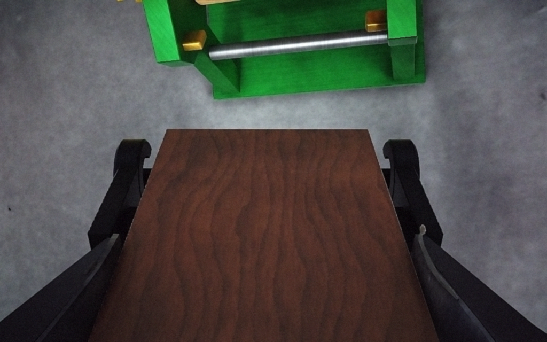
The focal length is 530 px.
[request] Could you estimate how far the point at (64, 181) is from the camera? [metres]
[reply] 0.376
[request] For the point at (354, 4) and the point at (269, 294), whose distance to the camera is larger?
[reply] point at (354, 4)
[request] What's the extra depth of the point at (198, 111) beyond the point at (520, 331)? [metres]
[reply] 0.257
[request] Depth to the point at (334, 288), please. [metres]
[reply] 0.115
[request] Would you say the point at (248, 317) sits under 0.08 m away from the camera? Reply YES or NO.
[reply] NO
